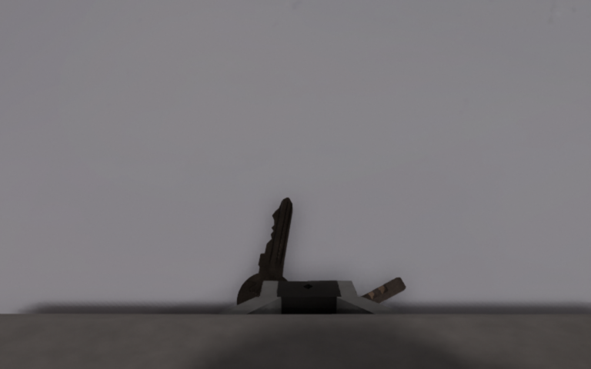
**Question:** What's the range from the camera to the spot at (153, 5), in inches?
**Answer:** roughly 8.1 inches

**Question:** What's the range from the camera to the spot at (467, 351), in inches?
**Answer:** roughly 3.1 inches

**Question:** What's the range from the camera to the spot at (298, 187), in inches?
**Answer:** roughly 6.7 inches

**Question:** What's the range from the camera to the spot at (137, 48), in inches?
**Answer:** roughly 7.7 inches

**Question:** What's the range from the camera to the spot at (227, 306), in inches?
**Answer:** roughly 6.0 inches

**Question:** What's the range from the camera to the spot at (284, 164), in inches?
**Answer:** roughly 6.9 inches

